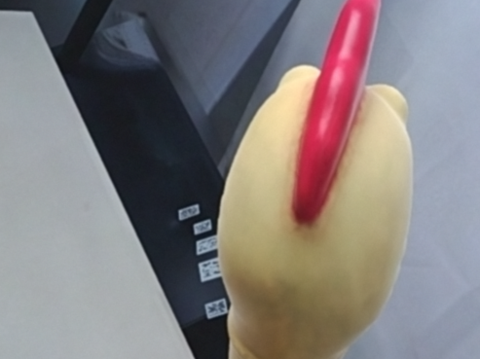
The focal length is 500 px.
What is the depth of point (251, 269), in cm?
8.5
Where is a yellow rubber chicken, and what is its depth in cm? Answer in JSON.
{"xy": [311, 194], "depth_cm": 7.4}
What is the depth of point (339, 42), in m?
0.08
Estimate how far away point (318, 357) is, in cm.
9.5
